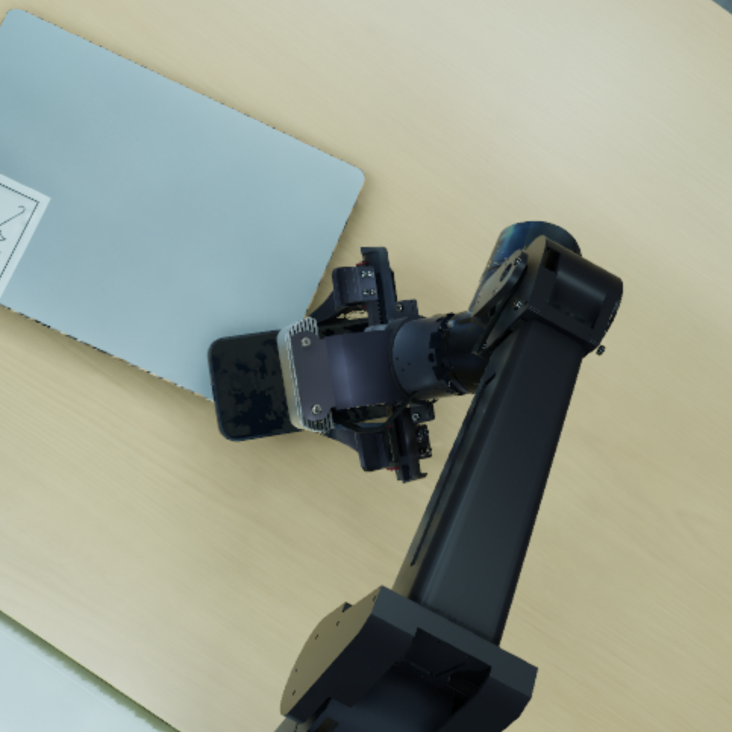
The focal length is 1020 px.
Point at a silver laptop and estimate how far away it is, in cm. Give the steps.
Pixel: (44, 209)
Edge pixels: (54, 330), (170, 78)
Size in the image = sqrt((170 - 54)^2 + (330 - 78)^2) = 277 px
Real size: about 22.7 cm
Depth = focal length * real size / size in the image = 1020 * 22.7 / 277 = 83.6 cm
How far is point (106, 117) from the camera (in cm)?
82.4
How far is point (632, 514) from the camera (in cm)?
86.3
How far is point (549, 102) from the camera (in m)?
0.89
